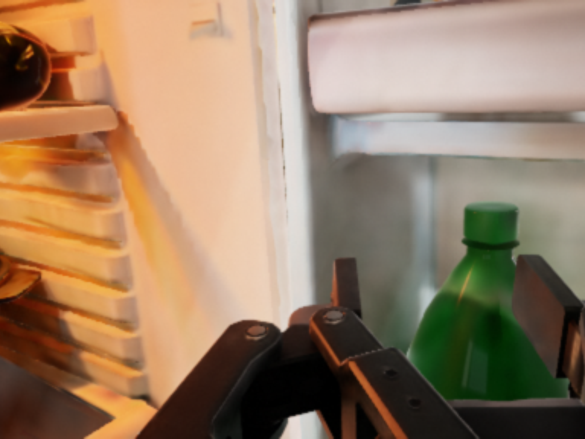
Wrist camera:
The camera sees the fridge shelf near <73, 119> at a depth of 43.4 cm.
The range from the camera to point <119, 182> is 49.6 cm.
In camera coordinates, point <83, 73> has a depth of 47.4 cm.
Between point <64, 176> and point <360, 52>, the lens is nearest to point <360, 52>.
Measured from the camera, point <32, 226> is 60.2 cm away.
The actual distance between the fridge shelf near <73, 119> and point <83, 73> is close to 6.5 cm.
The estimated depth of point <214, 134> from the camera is 41.7 cm.
